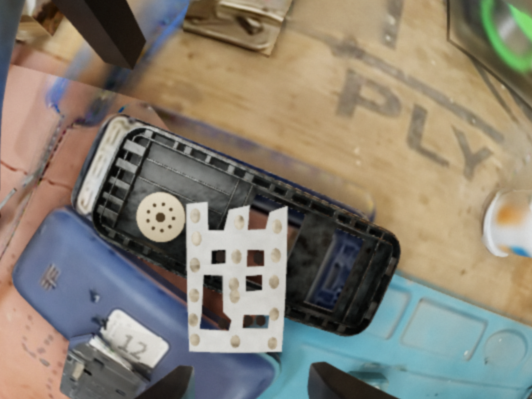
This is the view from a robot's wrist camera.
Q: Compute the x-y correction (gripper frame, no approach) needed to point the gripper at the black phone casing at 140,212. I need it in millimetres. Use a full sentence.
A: It's 37 mm to the left and 45 mm up in the gripper's frame.
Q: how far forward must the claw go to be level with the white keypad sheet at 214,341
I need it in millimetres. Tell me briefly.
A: Looks like 21 mm.
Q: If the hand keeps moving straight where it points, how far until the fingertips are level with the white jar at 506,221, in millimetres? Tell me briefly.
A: Around 31 mm forward.
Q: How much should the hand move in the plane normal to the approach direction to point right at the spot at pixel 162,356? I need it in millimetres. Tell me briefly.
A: You'd move 33 mm to the left and 13 mm down.
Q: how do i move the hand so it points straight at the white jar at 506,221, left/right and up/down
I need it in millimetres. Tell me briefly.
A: I'd say 124 mm to the right and 36 mm up.
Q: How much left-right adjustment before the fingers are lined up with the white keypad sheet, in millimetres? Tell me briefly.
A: For the white keypad sheet: 11 mm to the left.
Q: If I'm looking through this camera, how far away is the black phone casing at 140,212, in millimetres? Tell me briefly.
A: Its depth is about 105 mm.
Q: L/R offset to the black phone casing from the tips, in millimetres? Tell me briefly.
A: My estimate is 37 mm to the left.
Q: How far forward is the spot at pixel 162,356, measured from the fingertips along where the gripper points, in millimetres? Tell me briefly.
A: Roughly 34 mm ahead of the tips.
